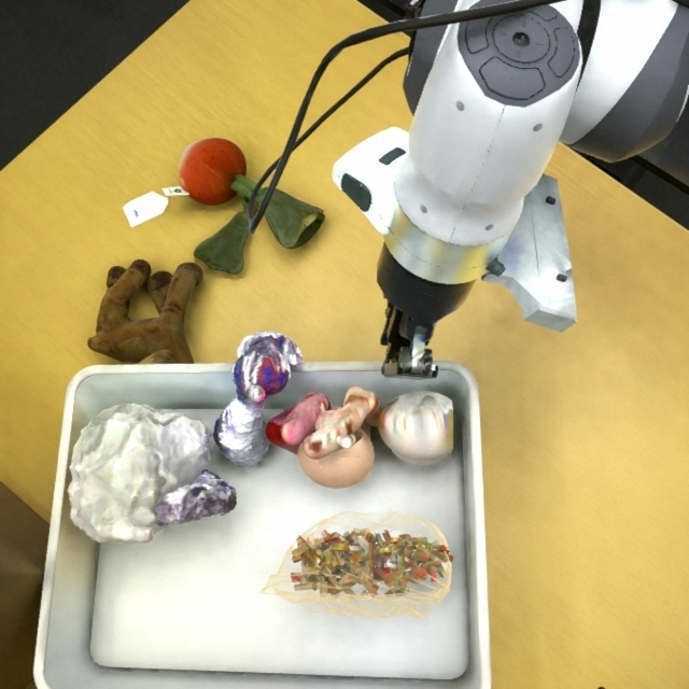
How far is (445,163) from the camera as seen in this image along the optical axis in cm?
48.4

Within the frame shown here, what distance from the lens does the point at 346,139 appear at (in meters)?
1.020

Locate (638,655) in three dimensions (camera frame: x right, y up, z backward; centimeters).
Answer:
(28.8, -30.4, -80.8)

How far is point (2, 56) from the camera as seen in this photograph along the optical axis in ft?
6.665

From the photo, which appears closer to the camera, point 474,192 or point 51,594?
point 474,192

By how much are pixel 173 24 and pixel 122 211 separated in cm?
28.0

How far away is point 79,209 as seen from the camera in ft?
3.345

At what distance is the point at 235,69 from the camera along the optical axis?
106.7 cm

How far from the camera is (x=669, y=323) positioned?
0.912 m

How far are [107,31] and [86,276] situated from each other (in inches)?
50.27

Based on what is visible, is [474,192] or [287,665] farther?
[287,665]

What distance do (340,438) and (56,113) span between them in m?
1.581

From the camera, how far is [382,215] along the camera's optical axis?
22.40 inches

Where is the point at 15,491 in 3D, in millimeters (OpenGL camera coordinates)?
(-363, -162, -912)

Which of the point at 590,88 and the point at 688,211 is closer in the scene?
the point at 590,88

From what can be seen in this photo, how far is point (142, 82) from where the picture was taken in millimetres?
1072

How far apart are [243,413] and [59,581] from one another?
218mm
